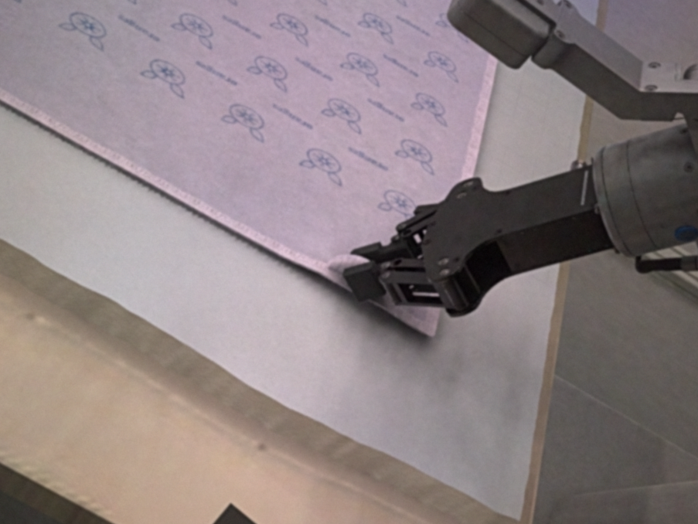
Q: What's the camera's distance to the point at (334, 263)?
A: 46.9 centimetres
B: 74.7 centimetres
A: B
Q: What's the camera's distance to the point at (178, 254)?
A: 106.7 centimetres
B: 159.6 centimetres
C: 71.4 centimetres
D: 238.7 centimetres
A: C
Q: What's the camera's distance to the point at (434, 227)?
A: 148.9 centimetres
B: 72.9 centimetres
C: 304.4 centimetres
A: B
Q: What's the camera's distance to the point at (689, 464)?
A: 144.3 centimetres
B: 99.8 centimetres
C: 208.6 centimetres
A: A
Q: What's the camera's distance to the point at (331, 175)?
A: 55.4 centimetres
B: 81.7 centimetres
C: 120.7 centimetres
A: B
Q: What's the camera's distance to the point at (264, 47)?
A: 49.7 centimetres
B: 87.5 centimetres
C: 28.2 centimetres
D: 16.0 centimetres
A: B
